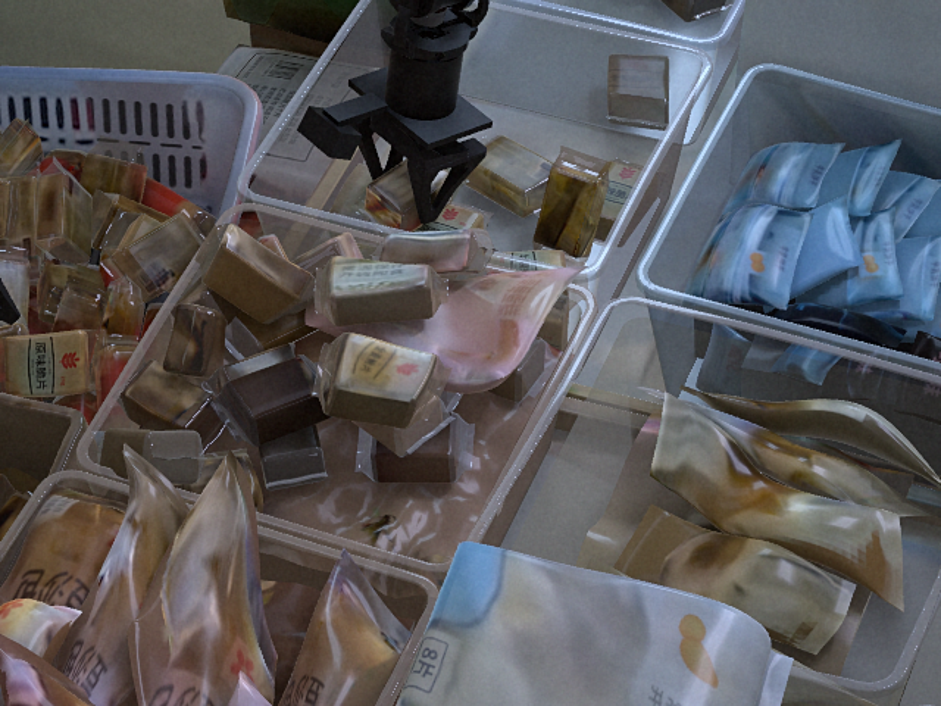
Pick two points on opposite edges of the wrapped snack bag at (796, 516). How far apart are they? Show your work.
True span ≈ 20.0 cm
Edges: (657, 442), (902, 572)
Span in the image = sqrt((902 - 657)^2 + (572 - 442)^2) = 277 px
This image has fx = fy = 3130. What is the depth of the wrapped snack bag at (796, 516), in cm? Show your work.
Distance = focal length * true span / span in the image = 3130 * 20.0 / 277 = 226.0 cm
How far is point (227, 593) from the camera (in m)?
2.077
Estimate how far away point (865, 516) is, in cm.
219.9
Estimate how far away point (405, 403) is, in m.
2.176
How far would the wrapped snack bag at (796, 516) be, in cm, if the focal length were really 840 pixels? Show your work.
Distance = focal length * true span / span in the image = 840 * 20.0 / 277 = 60.6 cm
